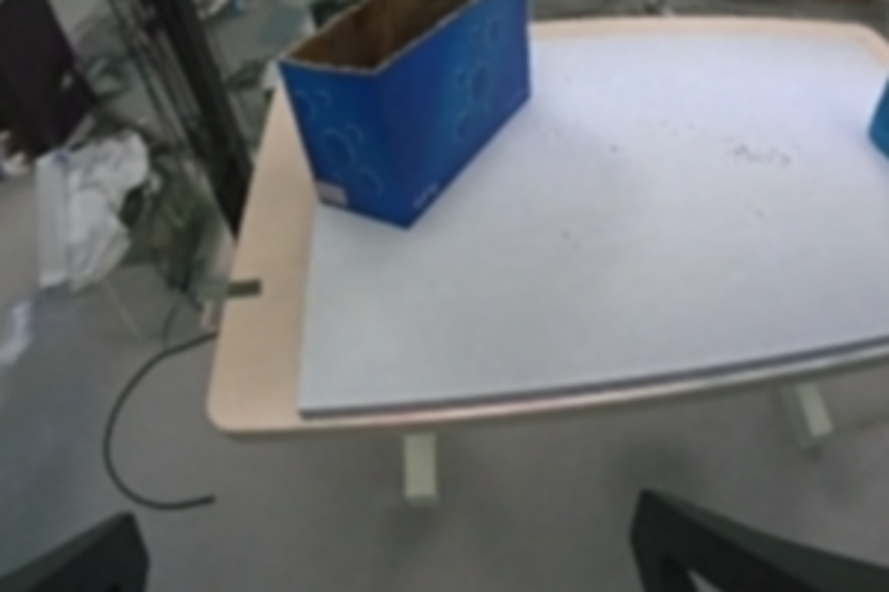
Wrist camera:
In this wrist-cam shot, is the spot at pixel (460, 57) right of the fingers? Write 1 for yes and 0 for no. 1
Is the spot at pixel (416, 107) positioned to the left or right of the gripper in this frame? Right.
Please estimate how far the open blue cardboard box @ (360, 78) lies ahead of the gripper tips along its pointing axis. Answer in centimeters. 34.4 cm.
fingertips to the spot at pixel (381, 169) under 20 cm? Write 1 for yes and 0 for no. 0
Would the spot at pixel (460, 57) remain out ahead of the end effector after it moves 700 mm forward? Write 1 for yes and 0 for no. 0
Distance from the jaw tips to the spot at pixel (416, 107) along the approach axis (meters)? 0.385 m.
